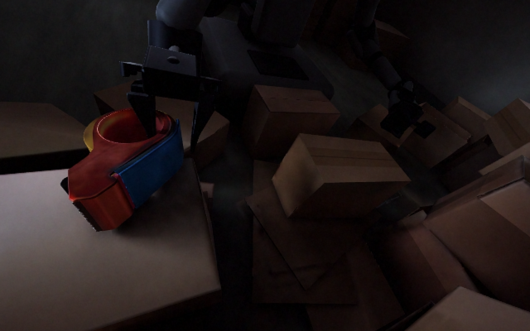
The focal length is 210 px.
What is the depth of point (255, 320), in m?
0.420
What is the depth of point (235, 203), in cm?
56.7
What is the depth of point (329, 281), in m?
0.486
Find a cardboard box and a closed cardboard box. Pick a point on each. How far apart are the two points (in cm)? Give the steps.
Cardboard box: pixel (318, 192), depth ≈ 43.9 cm
Closed cardboard box: pixel (305, 108), depth ≈ 60.8 cm
Difference across the image ≈ 22.2 cm
Depth difference = 60.8 − 43.9 = 16.9 cm
Straight-line distance = √(difference across the image² + depth difference²) = √(22.2² + 16.9²) = 27.9 cm
